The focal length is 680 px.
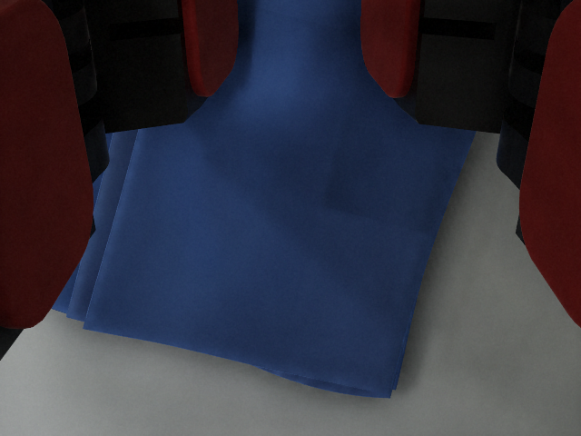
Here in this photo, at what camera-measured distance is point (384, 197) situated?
0.563 feet

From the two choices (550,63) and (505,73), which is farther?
(505,73)

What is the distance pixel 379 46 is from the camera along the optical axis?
0.139 meters

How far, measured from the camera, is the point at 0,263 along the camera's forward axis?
6.9 cm

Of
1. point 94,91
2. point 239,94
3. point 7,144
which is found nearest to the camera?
point 7,144

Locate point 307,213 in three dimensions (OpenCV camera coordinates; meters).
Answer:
(0.004, -0.001, 0.172)

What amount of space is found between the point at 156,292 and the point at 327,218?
4.7 cm

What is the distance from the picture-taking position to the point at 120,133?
176mm

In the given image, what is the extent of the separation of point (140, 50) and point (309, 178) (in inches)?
2.46

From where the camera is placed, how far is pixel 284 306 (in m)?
0.173

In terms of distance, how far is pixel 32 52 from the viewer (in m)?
0.074

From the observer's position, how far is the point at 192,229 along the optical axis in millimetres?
172

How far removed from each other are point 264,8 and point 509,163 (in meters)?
0.083

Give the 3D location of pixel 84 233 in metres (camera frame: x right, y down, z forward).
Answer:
(-0.027, 0.002, 0.091)

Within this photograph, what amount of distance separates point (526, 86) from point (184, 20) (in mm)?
61

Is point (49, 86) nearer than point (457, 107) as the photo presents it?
Yes

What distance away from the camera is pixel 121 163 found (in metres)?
0.176

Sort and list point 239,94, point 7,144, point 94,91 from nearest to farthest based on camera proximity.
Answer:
point 7,144 → point 94,91 → point 239,94

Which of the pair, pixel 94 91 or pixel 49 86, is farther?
pixel 94 91

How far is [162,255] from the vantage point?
173 mm

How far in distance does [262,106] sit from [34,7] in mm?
100

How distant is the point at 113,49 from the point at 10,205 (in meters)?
0.058

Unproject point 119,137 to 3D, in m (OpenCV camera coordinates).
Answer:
(-0.044, -0.021, 0.176)
